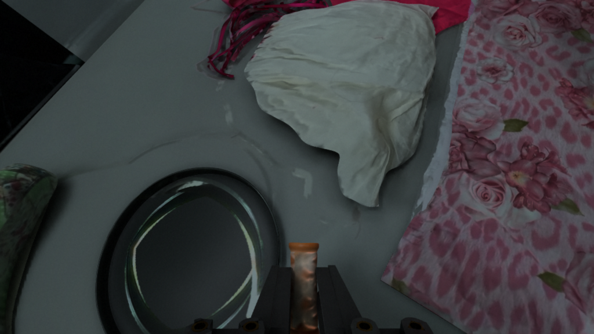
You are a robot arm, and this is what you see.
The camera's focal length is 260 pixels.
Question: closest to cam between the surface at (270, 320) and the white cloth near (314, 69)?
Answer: the surface at (270, 320)

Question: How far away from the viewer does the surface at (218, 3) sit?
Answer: roughly 0.439 m

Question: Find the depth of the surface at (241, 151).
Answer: roughly 0.318 m

